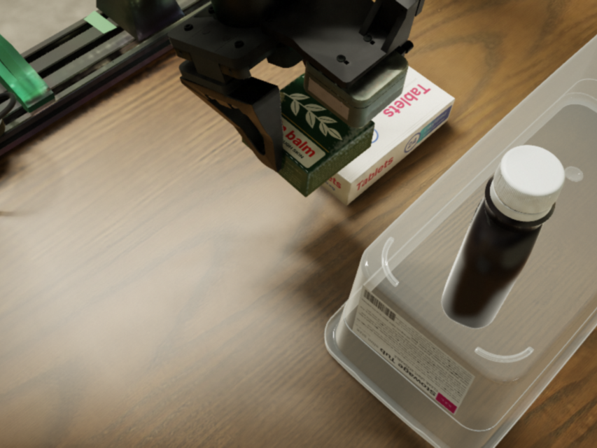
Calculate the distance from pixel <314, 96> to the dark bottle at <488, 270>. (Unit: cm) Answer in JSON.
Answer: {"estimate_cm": 13.0}
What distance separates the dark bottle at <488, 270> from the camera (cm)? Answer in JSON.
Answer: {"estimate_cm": 39.5}
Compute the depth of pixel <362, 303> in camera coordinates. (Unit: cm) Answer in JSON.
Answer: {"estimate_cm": 48.6}
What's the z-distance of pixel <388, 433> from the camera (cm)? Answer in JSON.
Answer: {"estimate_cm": 52.0}
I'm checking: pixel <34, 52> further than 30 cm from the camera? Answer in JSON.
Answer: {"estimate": true}
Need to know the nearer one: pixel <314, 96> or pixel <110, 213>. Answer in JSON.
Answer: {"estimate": "pixel <314, 96>"}
